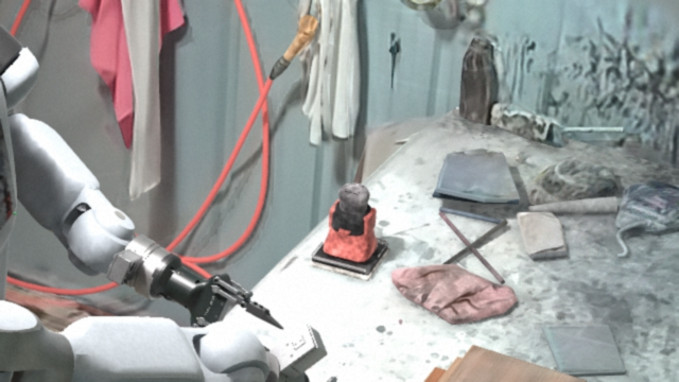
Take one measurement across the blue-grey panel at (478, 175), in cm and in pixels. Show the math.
Physical size ≈ 13.0 cm
Edges: (439, 174), (512, 177)
Size in pixels = √((512 − 439)² + (177 − 174)²) = 73 px
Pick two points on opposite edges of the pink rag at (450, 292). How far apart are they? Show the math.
Physical size ≈ 19.8 cm
Edges: (394, 269), (501, 314)
Size in pixels = √((501 − 394)² + (314 − 269)²) = 116 px
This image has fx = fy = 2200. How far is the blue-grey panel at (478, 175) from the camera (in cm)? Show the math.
Depth = focal length × physical size / size in pixels = 2200 × 13.0 / 73 = 391.8 cm
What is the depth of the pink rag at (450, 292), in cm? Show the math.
Depth = focal length × physical size / size in pixels = 2200 × 19.8 / 116 = 375.5 cm
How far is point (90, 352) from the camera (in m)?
2.449
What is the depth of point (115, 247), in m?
3.162
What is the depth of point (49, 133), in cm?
327.0
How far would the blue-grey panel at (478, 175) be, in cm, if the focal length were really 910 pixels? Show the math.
Depth = focal length × physical size / size in pixels = 910 × 13.0 / 73 = 162.1 cm
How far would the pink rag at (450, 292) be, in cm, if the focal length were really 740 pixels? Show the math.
Depth = focal length × physical size / size in pixels = 740 × 19.8 / 116 = 126.3 cm
